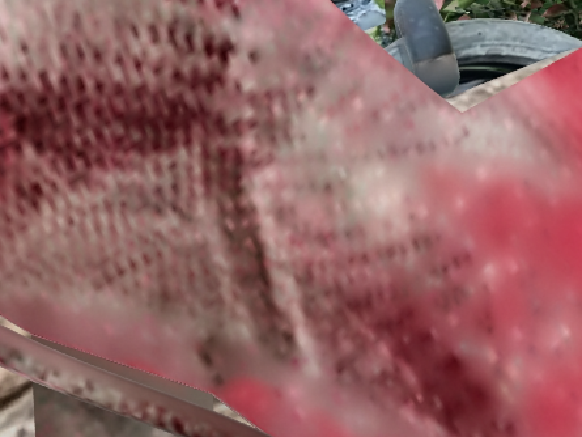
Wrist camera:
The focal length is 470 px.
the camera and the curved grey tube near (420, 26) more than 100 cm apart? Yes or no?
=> No
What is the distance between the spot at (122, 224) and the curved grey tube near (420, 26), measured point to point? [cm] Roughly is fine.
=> 68 cm
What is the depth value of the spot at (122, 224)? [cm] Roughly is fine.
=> 7 cm
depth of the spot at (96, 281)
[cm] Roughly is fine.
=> 7 cm
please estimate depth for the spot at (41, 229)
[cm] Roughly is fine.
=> 7 cm
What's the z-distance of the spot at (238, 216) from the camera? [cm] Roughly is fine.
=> 8 cm
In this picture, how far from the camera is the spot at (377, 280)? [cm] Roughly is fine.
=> 9 cm
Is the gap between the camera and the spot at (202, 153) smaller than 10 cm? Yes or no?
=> Yes
